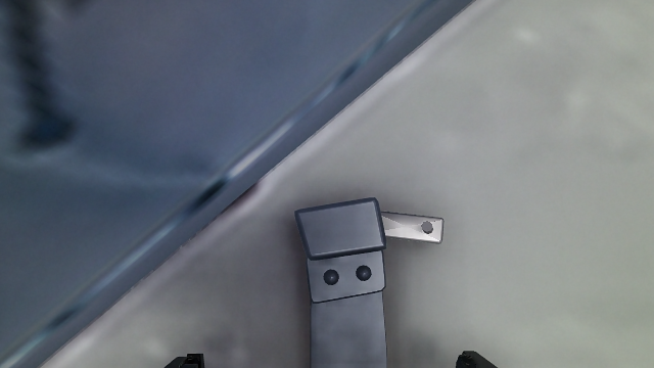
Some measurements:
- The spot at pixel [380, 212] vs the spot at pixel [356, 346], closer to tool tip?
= spot at pixel [356, 346]
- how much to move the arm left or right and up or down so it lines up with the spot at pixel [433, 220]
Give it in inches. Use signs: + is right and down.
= +1.1, -0.6
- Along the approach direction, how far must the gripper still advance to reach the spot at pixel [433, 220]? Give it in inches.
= 1.5
